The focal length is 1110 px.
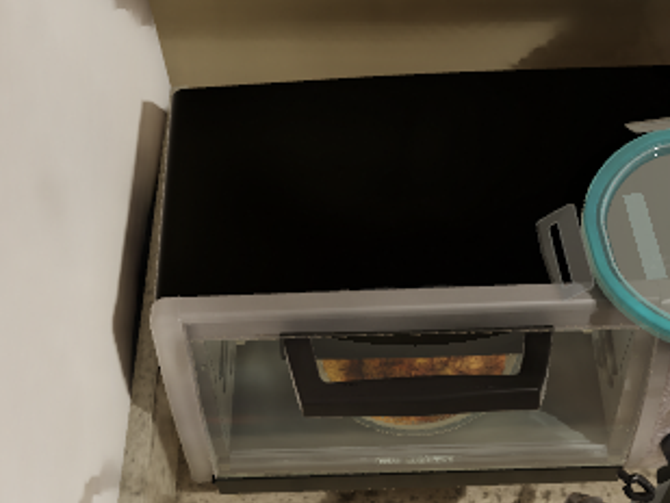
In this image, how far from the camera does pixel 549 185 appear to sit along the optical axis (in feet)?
2.392

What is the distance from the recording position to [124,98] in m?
0.778

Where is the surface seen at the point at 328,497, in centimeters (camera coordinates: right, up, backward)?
(-0.5, -18.4, -84.7)

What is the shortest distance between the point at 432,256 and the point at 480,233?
36 millimetres

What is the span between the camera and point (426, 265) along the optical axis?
0.702m

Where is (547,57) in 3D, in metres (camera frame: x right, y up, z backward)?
(0.177, 0.162, -0.912)

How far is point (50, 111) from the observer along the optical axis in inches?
23.84

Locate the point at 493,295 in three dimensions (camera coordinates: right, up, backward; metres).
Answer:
(0.098, -0.027, -0.685)

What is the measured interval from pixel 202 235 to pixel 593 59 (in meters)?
0.387

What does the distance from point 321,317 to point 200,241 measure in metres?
0.096

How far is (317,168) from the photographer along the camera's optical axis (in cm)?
74.7

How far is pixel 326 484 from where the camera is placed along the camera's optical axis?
801 millimetres

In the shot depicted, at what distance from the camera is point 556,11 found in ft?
2.847

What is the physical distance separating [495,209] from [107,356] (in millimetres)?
268

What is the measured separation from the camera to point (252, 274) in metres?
0.704

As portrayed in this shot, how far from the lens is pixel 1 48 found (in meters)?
0.527
